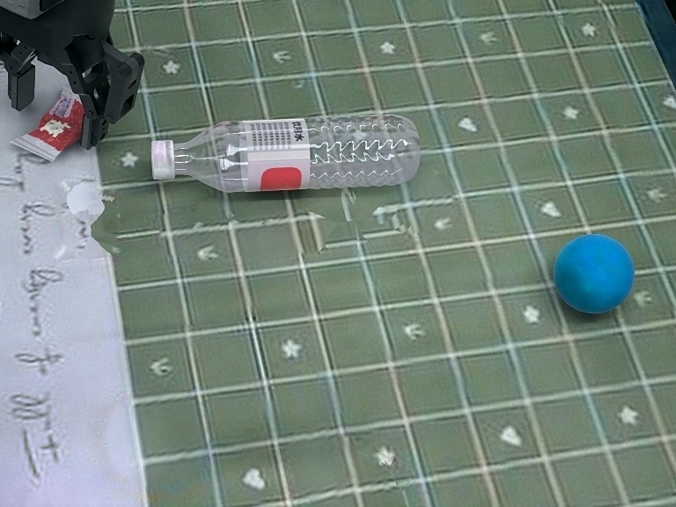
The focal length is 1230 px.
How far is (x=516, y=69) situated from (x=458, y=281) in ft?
0.786

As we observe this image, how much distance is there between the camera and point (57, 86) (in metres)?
1.055

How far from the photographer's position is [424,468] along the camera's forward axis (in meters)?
0.912

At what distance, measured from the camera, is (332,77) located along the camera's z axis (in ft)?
3.604

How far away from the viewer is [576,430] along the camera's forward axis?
94.4 cm

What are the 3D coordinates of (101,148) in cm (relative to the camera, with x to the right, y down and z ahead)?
(-19.7, -8.8, 102.7)

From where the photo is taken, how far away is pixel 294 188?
1007mm

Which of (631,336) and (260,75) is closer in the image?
(631,336)

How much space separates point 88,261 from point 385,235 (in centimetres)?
24.1

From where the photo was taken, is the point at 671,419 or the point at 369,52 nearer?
the point at 671,419

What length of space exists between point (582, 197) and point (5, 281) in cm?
48.6

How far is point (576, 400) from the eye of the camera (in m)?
0.958

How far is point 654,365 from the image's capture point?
0.983m

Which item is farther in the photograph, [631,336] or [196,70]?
[196,70]

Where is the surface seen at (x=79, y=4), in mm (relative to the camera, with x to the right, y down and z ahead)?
(-188, -181, 895)

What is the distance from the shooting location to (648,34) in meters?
1.175

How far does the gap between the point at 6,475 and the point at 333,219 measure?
331 mm
